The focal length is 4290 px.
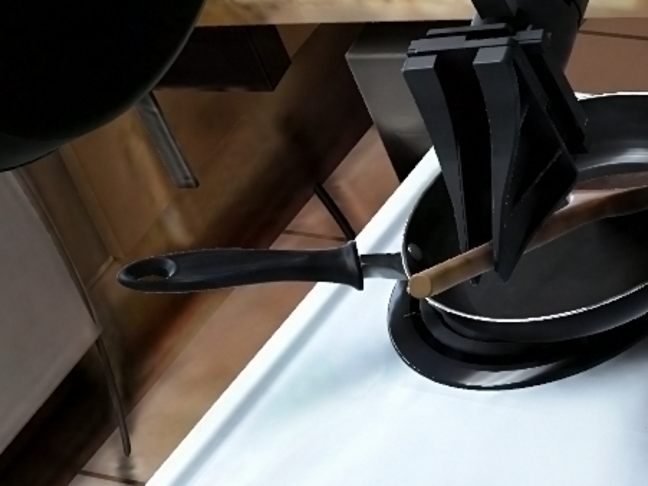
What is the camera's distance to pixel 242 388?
8.131ft

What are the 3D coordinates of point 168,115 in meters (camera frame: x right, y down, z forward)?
(-0.147, -0.120, 4.058)

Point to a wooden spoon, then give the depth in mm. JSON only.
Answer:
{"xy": [641, 194], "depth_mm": 2419}

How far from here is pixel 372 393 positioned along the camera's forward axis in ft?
8.01

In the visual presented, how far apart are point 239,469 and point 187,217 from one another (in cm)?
170.1

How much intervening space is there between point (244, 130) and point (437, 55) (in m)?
1.89

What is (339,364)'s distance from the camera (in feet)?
8.12

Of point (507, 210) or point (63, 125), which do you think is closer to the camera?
point (63, 125)

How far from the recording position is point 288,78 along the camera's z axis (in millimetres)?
4220

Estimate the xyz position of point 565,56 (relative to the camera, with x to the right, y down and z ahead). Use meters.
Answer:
(0.131, -0.101, 2.332)

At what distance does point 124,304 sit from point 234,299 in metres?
0.15

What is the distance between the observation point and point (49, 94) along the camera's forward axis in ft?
4.74

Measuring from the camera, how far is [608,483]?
7.571 feet

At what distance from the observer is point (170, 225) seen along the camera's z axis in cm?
410.3

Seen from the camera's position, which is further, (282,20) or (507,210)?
(282,20)

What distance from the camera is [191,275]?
2431 mm
